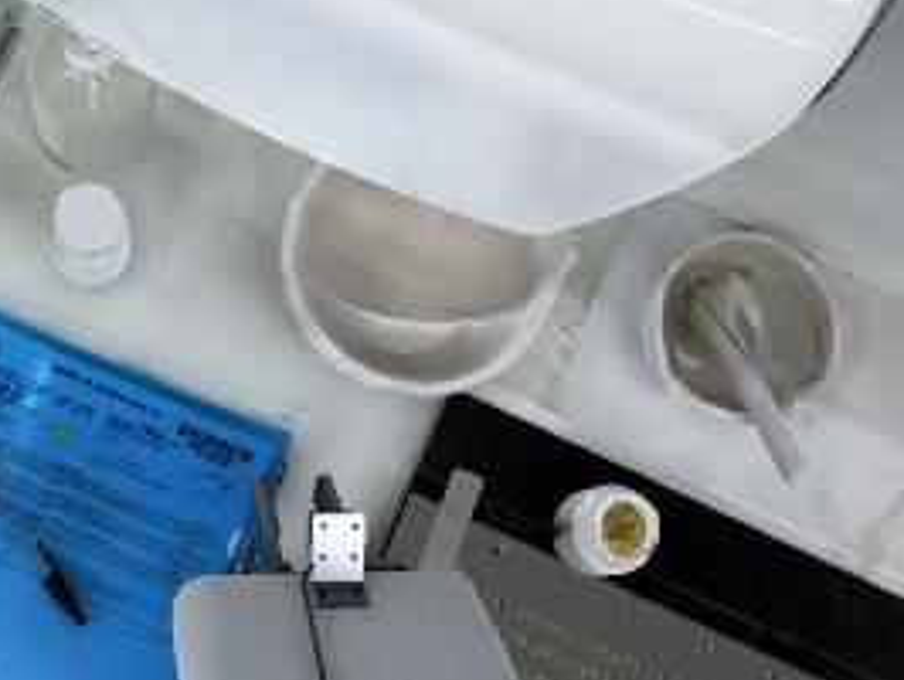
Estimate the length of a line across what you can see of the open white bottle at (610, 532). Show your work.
Actual size ≈ 6.6 cm
Endpoints: (553, 532), (659, 532)
Size in the image = 659 − 553 = 106 px
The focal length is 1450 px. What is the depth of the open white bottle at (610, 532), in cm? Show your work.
Distance from the camera = focal length × actual size ÷ size in the image = 1450 × 6.6 ÷ 106 = 90.3 cm
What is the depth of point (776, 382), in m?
0.950
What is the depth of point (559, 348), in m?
0.970
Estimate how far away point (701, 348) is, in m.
0.968
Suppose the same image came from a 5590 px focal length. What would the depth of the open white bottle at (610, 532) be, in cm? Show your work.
Distance from the camera = focal length × actual size ÷ size in the image = 5590 × 6.6 ÷ 106 = 348.1 cm
